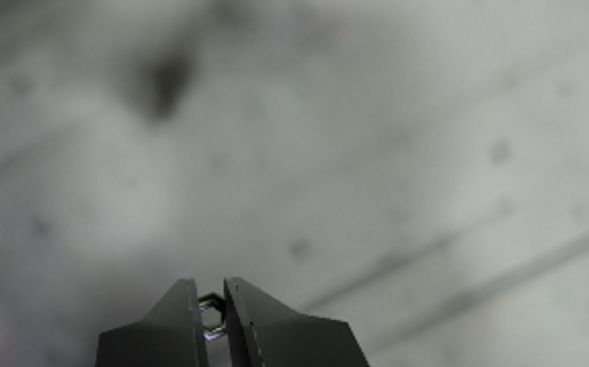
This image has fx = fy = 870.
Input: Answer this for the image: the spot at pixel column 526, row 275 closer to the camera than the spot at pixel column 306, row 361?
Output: No.
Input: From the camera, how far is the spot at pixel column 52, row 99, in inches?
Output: Approx. 7.3 inches.
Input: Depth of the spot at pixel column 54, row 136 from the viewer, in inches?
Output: Approx. 7.4 inches.
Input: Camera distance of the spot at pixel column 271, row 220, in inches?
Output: Approx. 7.8 inches.
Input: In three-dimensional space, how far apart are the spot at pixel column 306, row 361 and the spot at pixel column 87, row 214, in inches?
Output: Approx. 4.3 inches.
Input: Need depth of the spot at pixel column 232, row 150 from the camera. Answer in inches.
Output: Approx. 7.6 inches.
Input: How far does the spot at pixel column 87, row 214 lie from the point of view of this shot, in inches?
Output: Approx. 7.5 inches.
